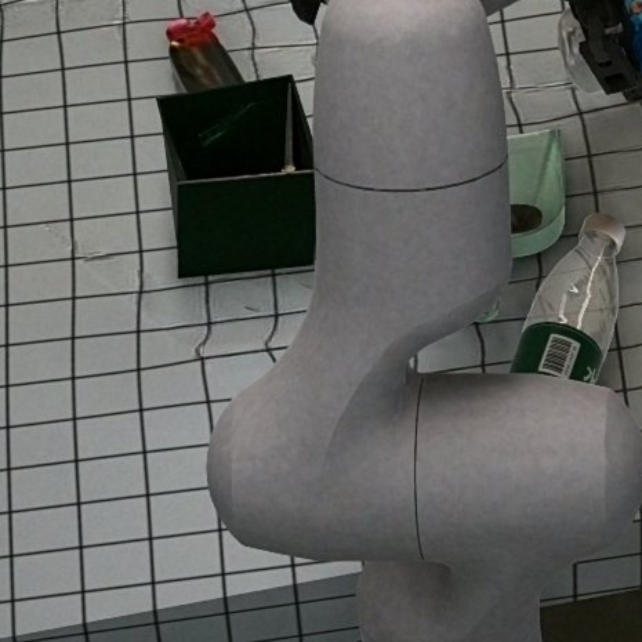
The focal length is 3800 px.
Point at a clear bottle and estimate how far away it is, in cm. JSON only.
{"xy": [558, 326], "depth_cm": 265.1}
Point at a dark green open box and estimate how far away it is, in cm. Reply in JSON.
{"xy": [222, 137], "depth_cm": 279.4}
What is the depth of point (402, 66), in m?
2.075
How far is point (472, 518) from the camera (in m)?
2.168
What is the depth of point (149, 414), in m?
2.704
